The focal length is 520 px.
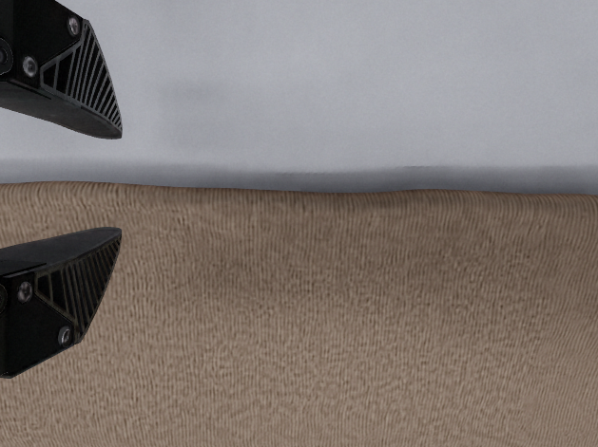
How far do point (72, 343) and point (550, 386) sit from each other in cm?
25.2

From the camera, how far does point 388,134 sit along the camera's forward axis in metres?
0.236

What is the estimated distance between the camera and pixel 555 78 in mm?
231

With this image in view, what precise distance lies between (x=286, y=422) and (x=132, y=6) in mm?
222

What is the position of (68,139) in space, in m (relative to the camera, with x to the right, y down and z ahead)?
(-0.103, -0.038, 0.227)

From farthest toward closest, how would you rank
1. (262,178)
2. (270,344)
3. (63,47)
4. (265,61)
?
(270,344) → (262,178) → (265,61) → (63,47)

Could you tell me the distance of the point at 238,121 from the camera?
0.229 metres

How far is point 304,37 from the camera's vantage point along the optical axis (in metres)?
0.217

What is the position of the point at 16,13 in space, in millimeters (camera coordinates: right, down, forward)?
(-66, -49, 116)

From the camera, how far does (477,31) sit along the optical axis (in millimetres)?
221

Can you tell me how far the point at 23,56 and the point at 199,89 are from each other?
4.19 inches

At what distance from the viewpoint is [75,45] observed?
14.2 centimetres

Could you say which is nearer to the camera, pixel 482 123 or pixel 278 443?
pixel 482 123

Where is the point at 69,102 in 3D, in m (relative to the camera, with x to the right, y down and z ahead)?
(-0.064, -0.034, 0.140)

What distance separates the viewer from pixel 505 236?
24.3 centimetres

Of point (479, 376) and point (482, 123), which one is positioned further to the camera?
point (479, 376)

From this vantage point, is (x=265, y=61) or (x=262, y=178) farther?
(x=262, y=178)

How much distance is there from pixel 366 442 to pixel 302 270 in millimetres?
120

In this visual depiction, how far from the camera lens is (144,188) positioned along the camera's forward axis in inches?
8.95

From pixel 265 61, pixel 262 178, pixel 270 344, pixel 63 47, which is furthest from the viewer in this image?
pixel 270 344

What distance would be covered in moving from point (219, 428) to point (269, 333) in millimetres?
67

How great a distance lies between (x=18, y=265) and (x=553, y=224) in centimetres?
21.8

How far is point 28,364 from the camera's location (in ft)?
0.422
